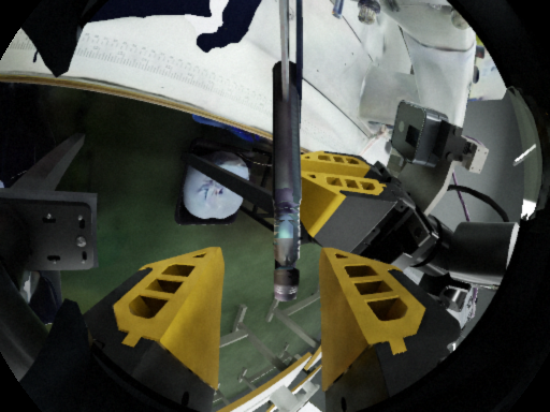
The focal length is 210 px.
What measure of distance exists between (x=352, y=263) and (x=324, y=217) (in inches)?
2.06

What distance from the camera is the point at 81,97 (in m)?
0.518

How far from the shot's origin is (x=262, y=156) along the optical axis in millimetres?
1332

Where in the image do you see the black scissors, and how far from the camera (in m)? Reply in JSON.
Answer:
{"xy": [291, 196], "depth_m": 0.086}

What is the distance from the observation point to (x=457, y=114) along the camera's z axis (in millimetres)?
248

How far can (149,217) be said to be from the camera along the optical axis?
3.133ft

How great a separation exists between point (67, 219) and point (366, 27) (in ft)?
2.056

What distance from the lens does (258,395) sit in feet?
3.127

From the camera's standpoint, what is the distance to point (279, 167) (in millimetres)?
88

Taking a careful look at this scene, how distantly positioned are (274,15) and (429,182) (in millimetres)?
277

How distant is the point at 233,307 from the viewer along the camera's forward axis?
1.751 meters

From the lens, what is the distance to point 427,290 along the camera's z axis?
18.7 centimetres

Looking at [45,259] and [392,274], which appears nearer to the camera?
[392,274]

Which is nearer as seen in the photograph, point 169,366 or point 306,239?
point 169,366

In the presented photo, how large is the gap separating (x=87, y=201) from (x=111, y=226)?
2.996 ft

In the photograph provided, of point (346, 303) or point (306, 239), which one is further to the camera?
point (306, 239)

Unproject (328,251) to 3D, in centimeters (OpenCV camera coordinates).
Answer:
(2.3, 1.9, 8.8)

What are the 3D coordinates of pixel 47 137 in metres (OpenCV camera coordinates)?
(-0.734, -0.220, 0.384)
